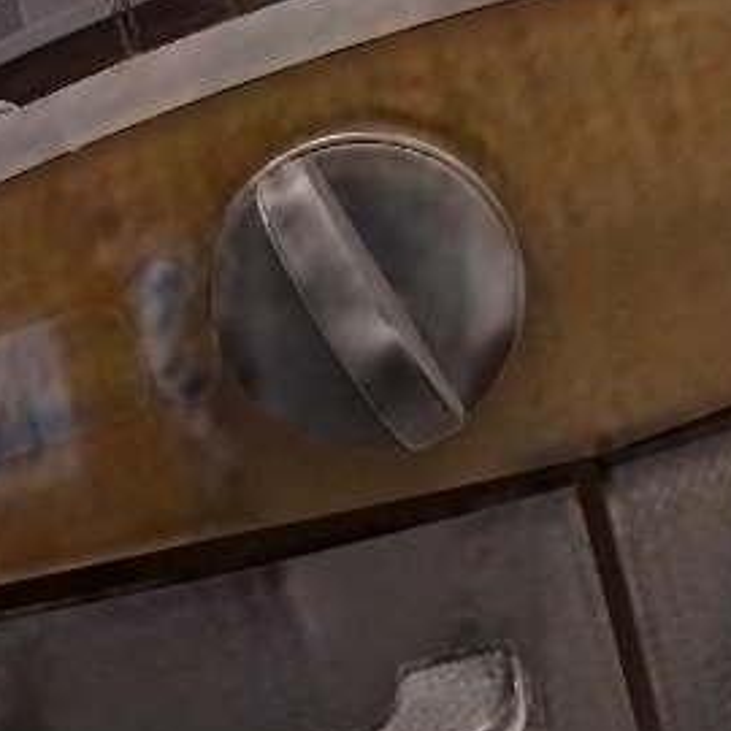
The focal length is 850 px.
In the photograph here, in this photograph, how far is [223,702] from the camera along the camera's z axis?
0.172 metres

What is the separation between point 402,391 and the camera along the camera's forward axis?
0.407ft

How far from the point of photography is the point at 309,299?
0.395 feet

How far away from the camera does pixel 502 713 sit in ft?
0.457

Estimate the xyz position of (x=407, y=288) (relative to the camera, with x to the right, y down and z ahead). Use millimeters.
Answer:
(7, -13, 140)

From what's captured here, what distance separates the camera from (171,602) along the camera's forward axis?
168 mm

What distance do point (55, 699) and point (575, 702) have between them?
0.117m

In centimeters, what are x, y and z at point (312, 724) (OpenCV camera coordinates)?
(-1.2, 7.7, 17.1)

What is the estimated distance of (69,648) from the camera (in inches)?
6.83

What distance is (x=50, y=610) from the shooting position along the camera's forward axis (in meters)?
0.173

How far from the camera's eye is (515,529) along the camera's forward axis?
0.518ft

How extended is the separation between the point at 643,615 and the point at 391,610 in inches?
2.04
